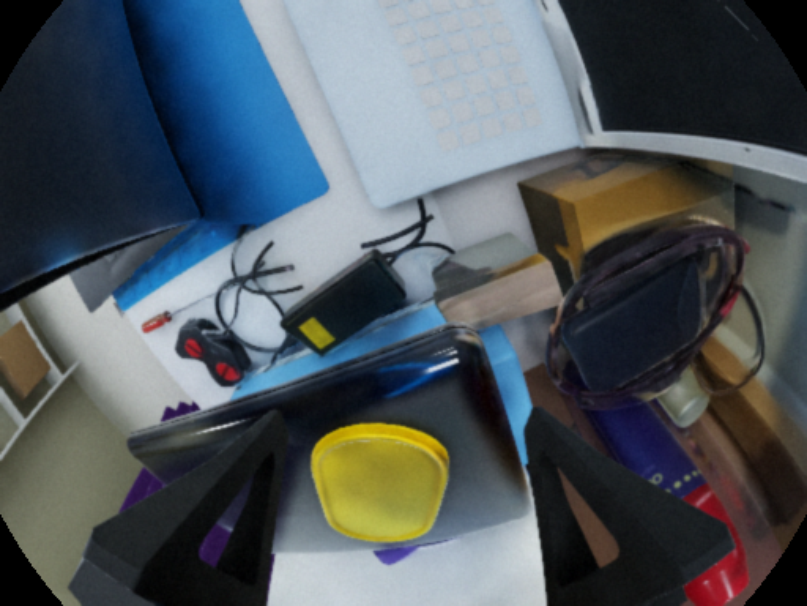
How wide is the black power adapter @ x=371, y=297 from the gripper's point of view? Approximately 2.1 inches.
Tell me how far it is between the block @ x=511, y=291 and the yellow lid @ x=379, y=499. It's about 6.8 inches.
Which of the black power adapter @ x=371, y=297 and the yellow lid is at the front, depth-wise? That would be the yellow lid.
